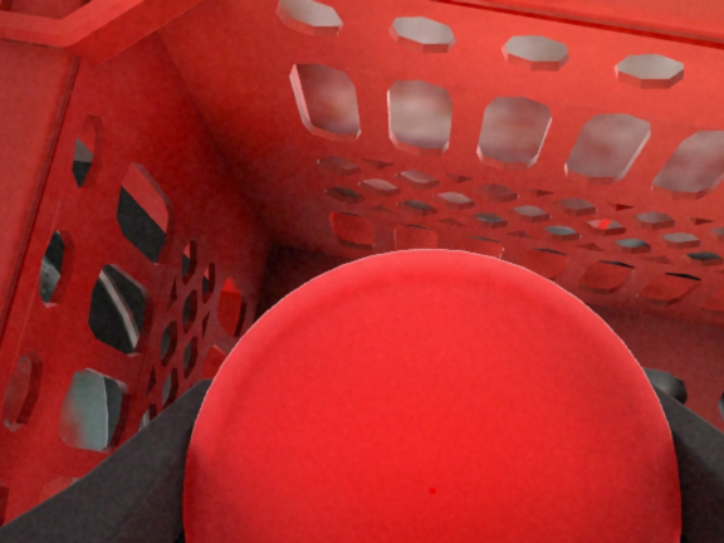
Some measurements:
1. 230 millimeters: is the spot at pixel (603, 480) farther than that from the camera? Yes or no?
no
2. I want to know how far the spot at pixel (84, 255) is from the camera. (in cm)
13.6 centimeters
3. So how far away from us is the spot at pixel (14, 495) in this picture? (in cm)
12.7 centimeters
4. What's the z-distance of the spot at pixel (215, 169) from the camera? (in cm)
19.4 centimeters
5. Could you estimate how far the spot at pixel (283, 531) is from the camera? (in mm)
100 millimeters
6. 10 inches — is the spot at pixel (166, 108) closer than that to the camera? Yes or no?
yes
